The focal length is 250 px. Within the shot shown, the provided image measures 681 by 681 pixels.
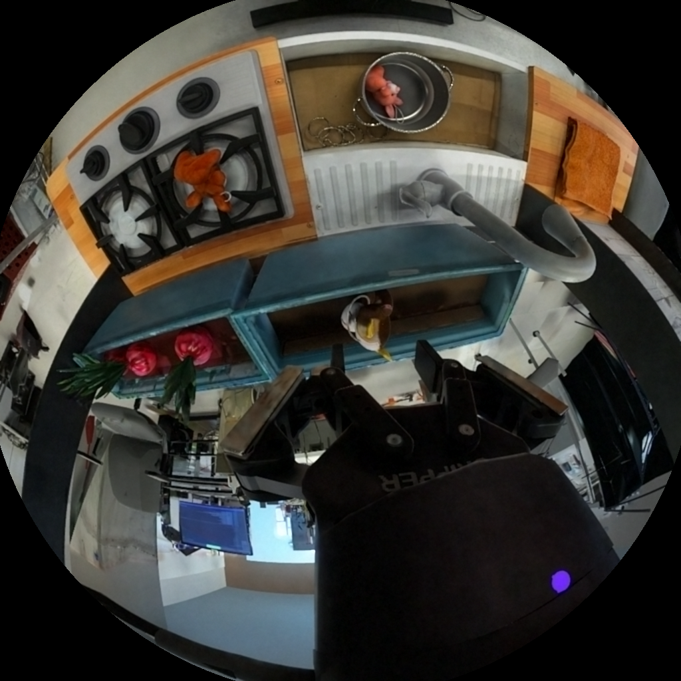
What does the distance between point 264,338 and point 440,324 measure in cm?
18.2

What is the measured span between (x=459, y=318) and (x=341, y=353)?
6.73 inches

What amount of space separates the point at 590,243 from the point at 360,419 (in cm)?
34.0

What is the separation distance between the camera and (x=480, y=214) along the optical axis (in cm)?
17.6

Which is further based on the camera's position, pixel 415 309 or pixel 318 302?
pixel 415 309

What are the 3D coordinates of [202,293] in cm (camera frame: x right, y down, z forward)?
(-13.6, -4.6, 21.2)

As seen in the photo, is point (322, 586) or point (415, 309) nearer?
point (322, 586)

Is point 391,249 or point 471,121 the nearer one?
point 391,249

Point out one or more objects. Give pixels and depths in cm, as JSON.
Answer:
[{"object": "plush toy", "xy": [372, 310], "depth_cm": 18.6}, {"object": "gray faucet", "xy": [570, 234], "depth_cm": 13.8}, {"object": "orange towel", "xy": [574, 198], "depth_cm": 22.0}, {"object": "pink doll", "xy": [384, 97], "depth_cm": 20.3}, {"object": "toy root vegetable", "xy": [139, 360], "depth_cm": 20.8}, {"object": "silver metal pot", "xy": [423, 94], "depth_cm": 21.4}]

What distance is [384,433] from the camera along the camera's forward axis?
2.90 inches

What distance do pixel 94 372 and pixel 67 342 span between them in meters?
0.098

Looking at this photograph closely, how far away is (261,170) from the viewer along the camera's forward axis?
20.8 centimetres

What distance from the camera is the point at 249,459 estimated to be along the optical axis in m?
0.068

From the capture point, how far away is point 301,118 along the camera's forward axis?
241mm

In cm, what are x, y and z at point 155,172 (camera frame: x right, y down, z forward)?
(-20.8, -18.9, 17.4)

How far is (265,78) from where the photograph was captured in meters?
0.141

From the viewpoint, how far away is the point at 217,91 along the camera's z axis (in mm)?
131

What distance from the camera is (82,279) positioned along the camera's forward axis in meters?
0.743
